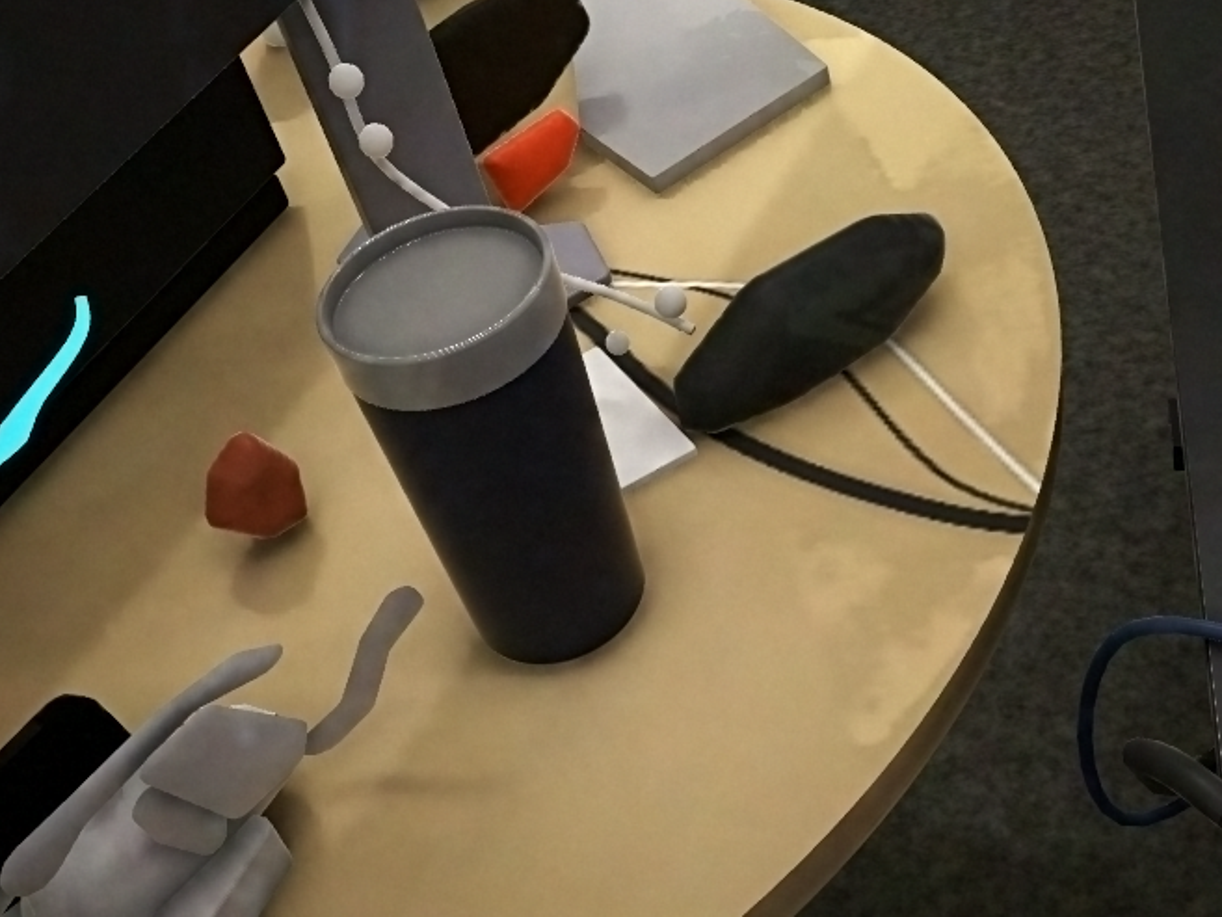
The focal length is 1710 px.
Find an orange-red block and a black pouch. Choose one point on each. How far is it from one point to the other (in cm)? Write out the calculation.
Orange-red block: at (534, 159), depth ~ 94.1 cm
Black pouch: at (813, 302), depth ~ 76.9 cm
Difference in the image plane ~ 16.2 cm
Depth difference = 94.1 - 76.9 = 17.2 cm
Total distance = sqrt(difference in the image plane**2 + depth difference**2) = sqrt(16.2**2 + 17.2**2) = 23.6 cm
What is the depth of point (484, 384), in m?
0.60
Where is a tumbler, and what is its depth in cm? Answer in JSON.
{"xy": [460, 279], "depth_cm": 63.3}
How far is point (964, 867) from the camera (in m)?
1.39
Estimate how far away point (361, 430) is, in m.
0.86
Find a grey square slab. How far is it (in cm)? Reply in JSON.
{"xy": [642, 49], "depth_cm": 104.6}
